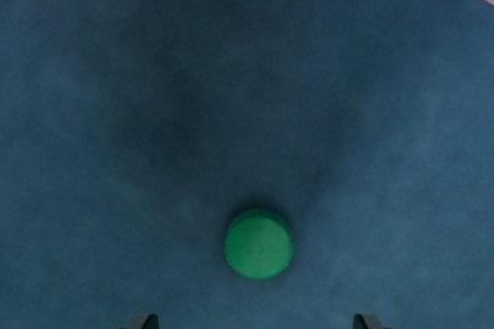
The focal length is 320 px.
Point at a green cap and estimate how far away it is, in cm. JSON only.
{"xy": [272, 249], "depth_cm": 19.2}
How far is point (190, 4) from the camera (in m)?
0.171
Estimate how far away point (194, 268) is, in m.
0.214
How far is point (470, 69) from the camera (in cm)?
18.0
